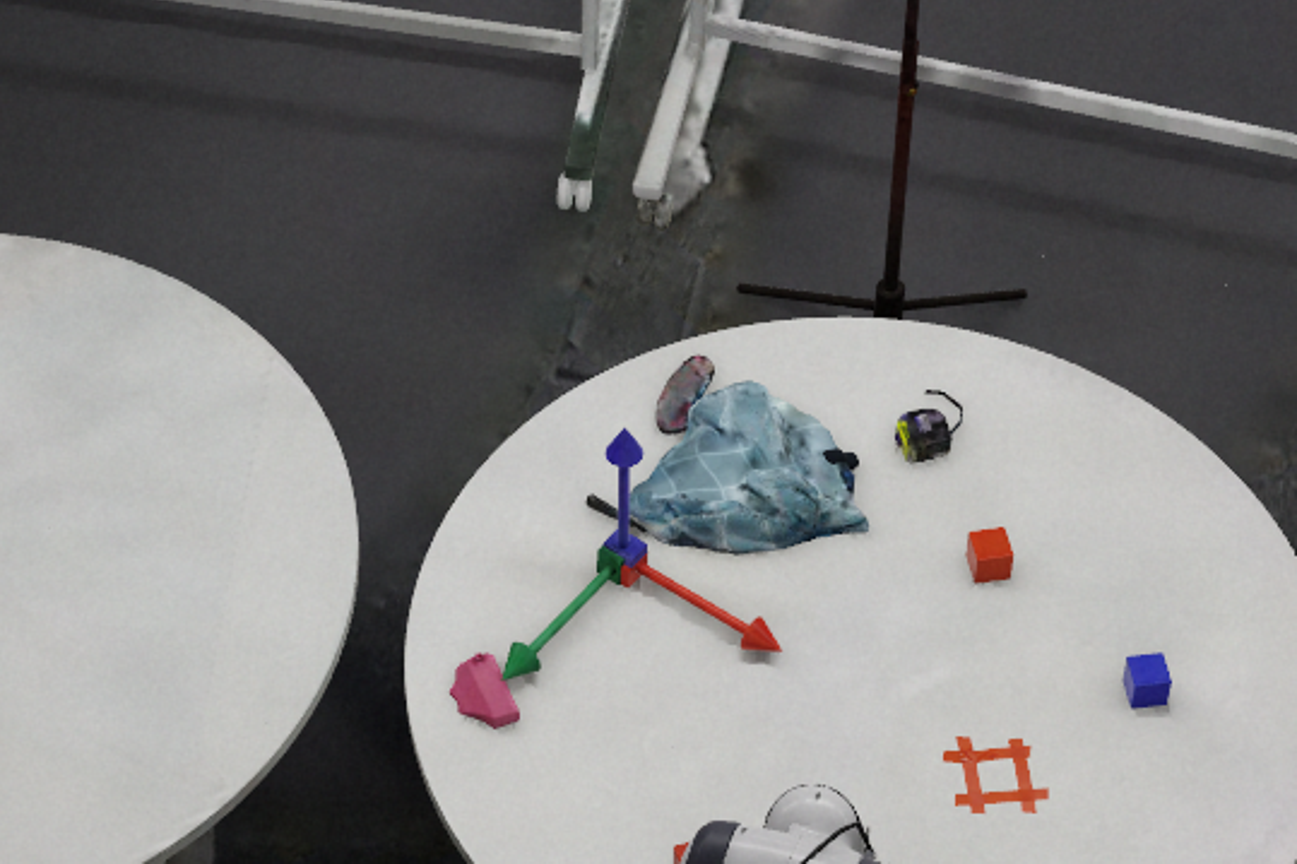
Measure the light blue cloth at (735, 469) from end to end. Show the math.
Physical span ≈ 28.6 cm
Endpoints: (637, 484), (847, 452)
Apparent span = √((847 - 637)² + (484 - 452)²) = 212 px
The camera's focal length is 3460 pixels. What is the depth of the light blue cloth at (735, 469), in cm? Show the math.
Depth = focal length · physical span / apparent span = 3460 · 28.6 / 212 = 466.8 cm
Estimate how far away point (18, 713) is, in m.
4.418
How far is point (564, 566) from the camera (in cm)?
457.2
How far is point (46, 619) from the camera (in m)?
4.518
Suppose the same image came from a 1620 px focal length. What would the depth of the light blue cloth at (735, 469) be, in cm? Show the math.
Depth = focal length · physical span / apparent span = 1620 · 28.6 / 212 = 218.5 cm
